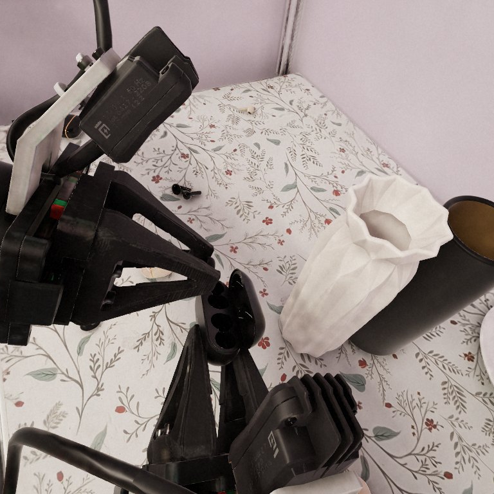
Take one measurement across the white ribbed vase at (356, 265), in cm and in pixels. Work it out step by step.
Real size ≈ 7.6 cm
Edges: (322, 231), (392, 300)
Apparent size = √((392 - 322)² + (300 - 231)²) = 98 px
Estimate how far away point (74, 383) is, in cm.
32.5
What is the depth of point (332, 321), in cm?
26.4
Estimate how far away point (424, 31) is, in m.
0.476
